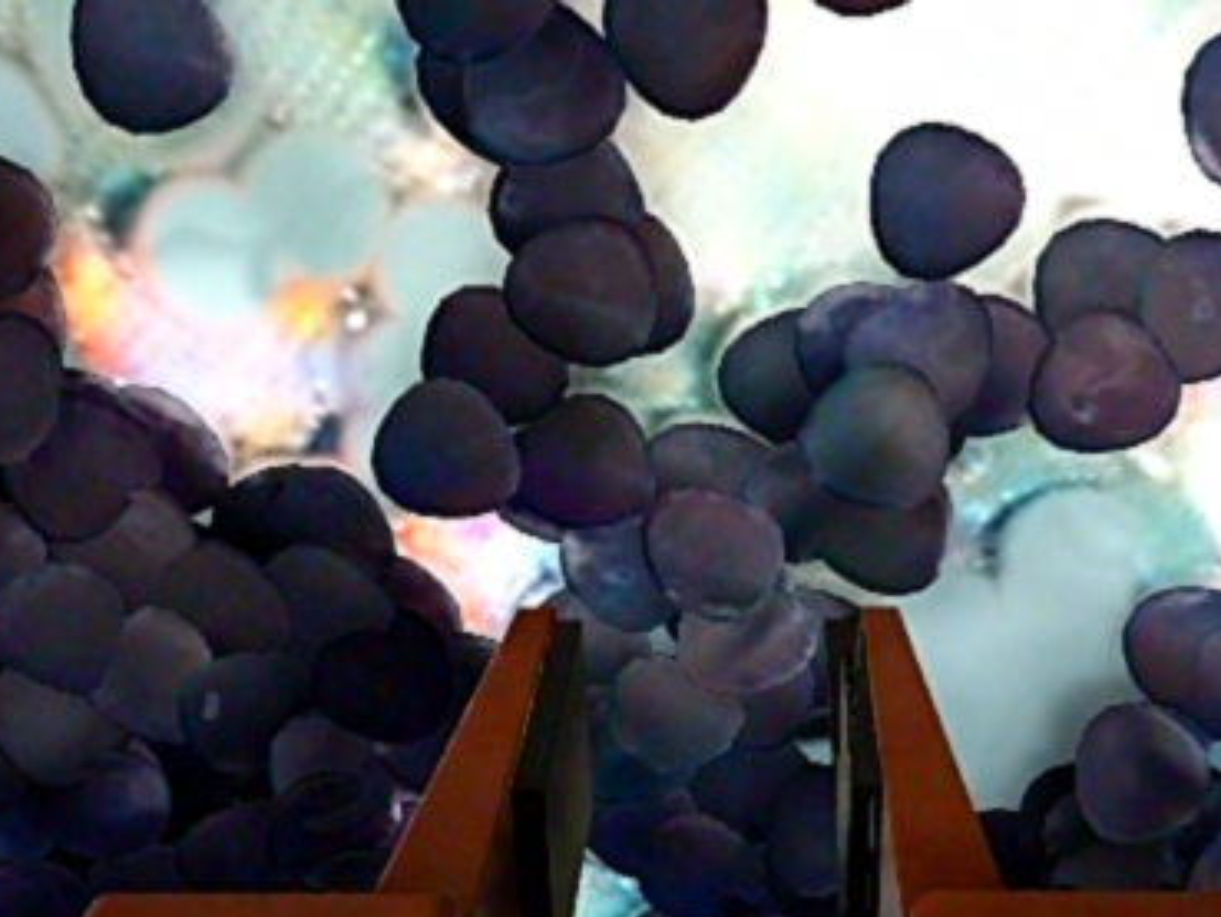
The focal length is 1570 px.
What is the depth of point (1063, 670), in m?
0.231
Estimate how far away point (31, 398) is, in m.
0.202
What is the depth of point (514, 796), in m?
0.141
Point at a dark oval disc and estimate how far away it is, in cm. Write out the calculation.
Pixel: (81, 587)
Opposite edges: (59, 790), (244, 552)
Size in the image = √((244 - 59)² + (790 - 552)²) = 301 px
Physical size ≈ 4.3 cm
Distance = focal length · physical size / size in the image = 1570 · 4.3 / 301 = 22.4 cm
